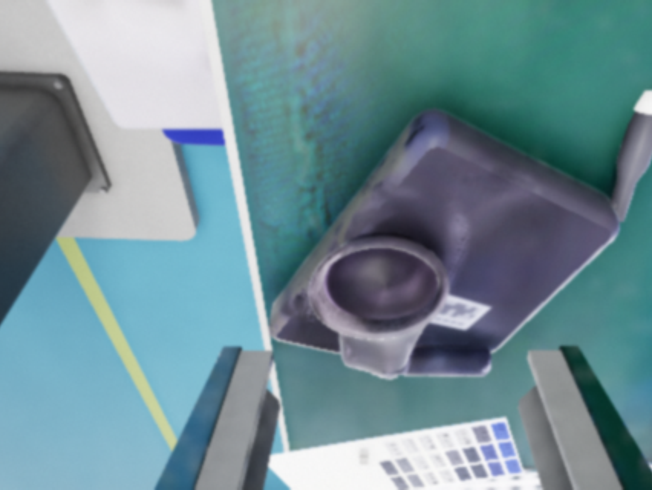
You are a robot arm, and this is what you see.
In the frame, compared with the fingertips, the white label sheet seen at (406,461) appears lower.
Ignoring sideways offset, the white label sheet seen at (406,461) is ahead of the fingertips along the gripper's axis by 4.9 in.
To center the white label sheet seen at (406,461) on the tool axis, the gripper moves 0.5 in right and 8.0 in down.
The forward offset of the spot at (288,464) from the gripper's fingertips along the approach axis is 4.9 in.
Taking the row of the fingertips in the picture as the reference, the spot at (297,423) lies below it.
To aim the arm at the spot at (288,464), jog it 2.6 in left and 8.2 in down.
